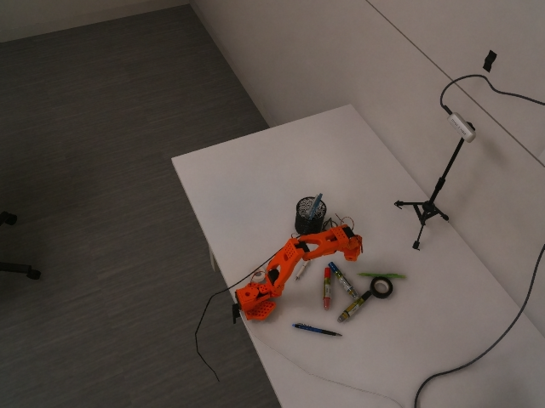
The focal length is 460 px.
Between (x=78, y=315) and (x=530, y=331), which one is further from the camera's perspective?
(x=78, y=315)

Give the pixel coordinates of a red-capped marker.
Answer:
(326, 298)

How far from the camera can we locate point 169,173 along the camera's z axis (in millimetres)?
2502

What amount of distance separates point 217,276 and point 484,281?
1.19 meters

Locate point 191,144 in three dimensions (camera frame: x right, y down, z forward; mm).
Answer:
(-472, -348, 2641)

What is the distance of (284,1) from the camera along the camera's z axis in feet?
6.70

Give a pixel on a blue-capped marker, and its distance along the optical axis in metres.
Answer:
(352,290), 1.300 metres

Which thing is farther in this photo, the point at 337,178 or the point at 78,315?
the point at 78,315

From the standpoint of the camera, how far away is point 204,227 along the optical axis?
1434mm

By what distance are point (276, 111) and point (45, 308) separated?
1.54 m

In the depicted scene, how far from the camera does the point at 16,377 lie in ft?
6.03

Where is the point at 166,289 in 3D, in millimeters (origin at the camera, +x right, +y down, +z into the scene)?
(-488, 394, 2093)

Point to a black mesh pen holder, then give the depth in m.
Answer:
(316, 225), 1.371 m

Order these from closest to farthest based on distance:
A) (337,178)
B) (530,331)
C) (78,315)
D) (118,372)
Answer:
(530,331) < (337,178) < (118,372) < (78,315)

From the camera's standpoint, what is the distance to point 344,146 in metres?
1.67

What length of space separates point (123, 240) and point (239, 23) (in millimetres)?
1421

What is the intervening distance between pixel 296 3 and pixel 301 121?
580 millimetres

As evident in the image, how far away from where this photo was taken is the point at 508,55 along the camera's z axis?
3.506 feet

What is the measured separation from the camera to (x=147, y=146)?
2.62 metres

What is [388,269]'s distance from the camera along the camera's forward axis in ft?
4.49

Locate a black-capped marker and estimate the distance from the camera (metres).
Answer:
(354, 308), 1.269 metres
